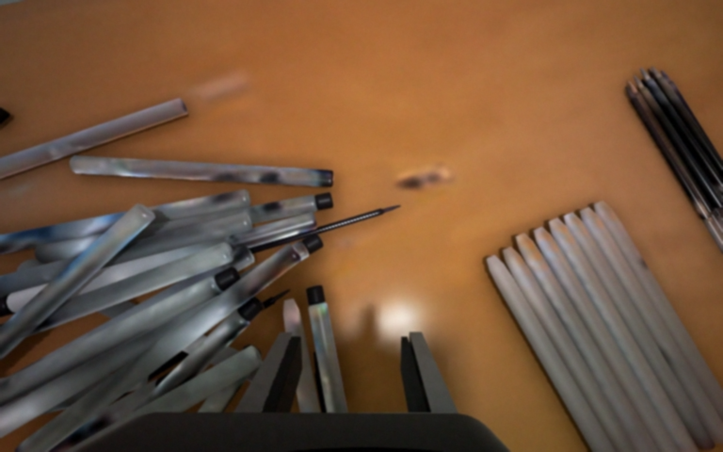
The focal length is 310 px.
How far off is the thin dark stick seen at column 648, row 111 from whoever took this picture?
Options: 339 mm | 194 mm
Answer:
194 mm
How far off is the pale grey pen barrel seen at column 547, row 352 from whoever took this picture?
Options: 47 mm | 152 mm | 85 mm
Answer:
152 mm
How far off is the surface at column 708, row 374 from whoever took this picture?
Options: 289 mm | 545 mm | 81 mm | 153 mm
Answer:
153 mm
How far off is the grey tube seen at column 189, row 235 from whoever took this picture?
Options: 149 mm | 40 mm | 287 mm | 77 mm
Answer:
149 mm
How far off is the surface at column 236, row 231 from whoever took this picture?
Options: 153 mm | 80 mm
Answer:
153 mm
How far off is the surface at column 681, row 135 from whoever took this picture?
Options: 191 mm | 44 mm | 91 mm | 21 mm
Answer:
191 mm
